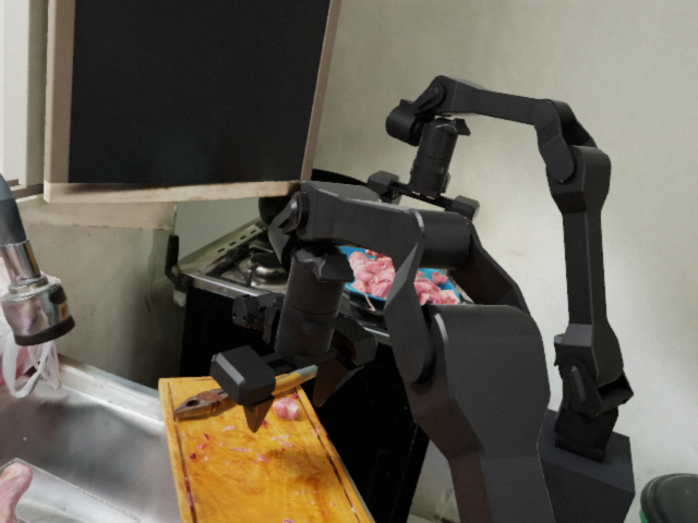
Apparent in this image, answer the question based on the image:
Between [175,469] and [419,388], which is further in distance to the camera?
[175,469]

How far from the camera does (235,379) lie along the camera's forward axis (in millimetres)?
582

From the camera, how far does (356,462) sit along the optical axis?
1098mm

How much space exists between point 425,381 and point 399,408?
2.338 feet

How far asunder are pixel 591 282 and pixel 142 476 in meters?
0.61

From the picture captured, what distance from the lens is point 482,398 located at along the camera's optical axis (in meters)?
0.33

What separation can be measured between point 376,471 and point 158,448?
483 millimetres

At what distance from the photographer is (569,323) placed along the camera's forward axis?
0.82 meters

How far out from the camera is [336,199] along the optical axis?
0.53 metres

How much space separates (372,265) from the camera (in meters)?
1.07

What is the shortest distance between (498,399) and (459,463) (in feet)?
0.14

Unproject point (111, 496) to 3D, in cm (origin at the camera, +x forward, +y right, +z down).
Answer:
(74.5, -28.7, 28.5)

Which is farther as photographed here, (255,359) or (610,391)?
(610,391)

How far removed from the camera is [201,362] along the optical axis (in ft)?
3.71

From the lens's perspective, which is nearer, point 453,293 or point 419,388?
point 419,388

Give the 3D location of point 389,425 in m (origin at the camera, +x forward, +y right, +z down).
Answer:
(1.056, 0.070, 0.282)

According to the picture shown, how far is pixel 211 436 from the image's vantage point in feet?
2.25
